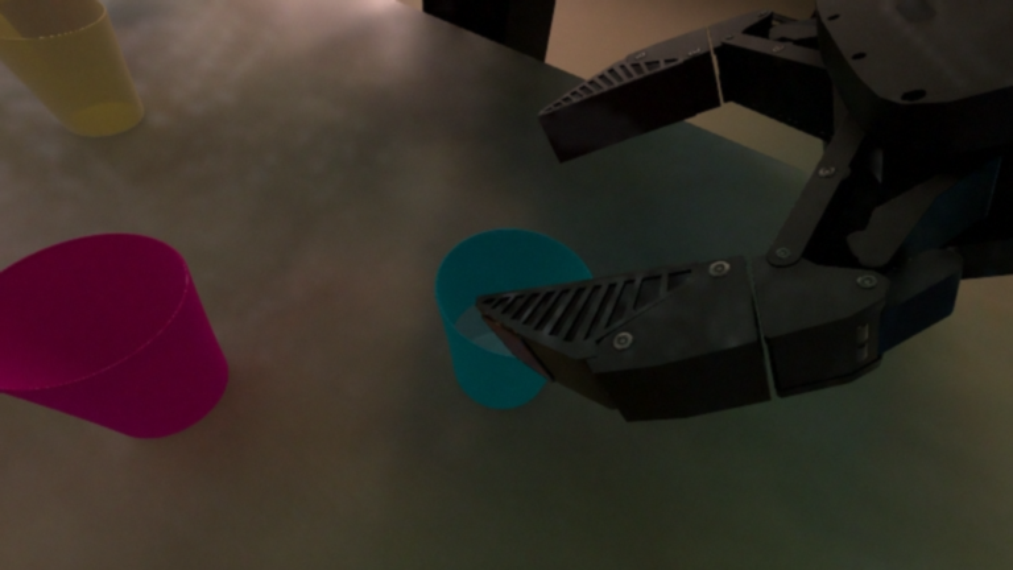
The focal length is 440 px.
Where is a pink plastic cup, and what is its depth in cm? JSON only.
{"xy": [135, 363], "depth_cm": 17.6}
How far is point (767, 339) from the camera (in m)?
0.087
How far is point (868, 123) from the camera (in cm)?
10.2
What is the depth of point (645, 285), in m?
0.111
